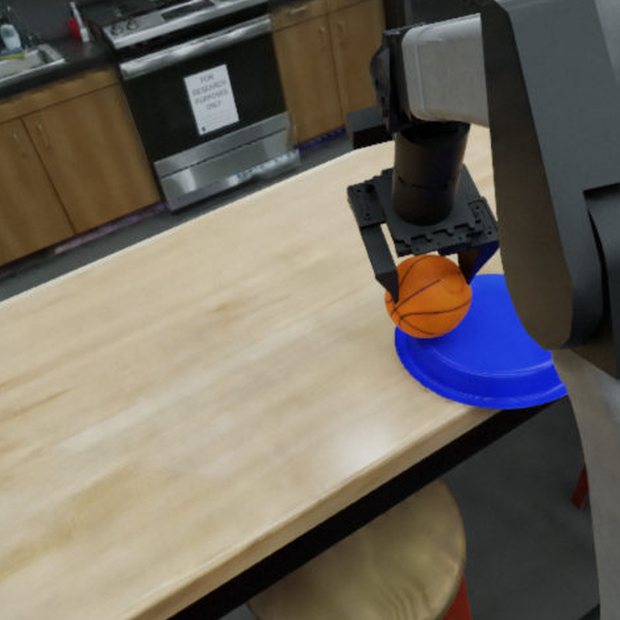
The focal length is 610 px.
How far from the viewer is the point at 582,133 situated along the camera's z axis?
197 millimetres

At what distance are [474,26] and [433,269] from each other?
1.116ft

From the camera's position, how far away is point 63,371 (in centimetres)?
77.6

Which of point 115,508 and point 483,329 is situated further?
point 483,329

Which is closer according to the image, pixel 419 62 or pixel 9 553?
pixel 419 62

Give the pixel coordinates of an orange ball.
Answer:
(437, 295)

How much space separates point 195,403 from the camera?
0.69m

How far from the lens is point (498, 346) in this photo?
25.64 inches

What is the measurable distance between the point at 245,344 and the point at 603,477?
54.5 cm

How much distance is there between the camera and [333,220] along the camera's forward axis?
0.95m

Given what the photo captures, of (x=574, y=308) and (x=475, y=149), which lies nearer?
(x=574, y=308)

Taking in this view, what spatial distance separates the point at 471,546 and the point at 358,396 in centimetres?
108.9

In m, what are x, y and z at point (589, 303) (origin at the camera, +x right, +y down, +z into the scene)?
(0.090, -0.002, 0.198)

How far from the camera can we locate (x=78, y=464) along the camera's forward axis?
2.144 ft

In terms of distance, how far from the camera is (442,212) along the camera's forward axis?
1.777ft

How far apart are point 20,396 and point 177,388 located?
0.21 metres

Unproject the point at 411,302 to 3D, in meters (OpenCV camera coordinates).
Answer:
(0.101, -0.008, 0.612)

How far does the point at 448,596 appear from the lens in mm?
788
